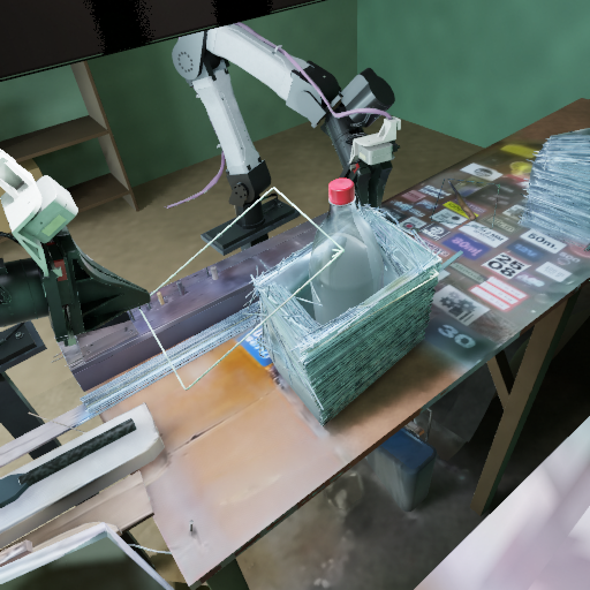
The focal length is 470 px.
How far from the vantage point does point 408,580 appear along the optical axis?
1.45 m

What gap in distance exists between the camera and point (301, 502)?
24.63 inches

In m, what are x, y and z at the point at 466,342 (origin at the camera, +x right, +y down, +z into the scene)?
(0.287, 0.080, 0.785)

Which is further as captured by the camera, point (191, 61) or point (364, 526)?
point (364, 526)

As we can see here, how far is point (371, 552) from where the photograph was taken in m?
1.52

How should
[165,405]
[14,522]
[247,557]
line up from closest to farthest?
[14,522], [165,405], [247,557]

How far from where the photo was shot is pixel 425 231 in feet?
3.40

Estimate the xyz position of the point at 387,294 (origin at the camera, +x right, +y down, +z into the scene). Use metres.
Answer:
(0.117, -0.001, 0.591)

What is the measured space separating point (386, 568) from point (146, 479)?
1.14 m

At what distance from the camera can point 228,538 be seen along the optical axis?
22.91 inches

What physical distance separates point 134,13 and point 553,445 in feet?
6.45

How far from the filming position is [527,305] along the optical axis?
837 mm

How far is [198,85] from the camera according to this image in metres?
0.90

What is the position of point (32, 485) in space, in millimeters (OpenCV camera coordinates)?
(-349, 254, 625)

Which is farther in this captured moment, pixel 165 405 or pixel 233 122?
pixel 233 122

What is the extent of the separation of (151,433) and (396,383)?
376 mm

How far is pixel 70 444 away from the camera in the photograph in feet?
2.20

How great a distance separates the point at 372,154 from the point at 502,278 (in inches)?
15.14

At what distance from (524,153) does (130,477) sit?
1.22m

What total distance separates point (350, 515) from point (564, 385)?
41.09 inches

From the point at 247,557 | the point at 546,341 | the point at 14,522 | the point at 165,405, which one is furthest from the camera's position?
the point at 247,557

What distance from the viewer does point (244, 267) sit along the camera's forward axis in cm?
90.4

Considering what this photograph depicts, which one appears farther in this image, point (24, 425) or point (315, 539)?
point (315, 539)
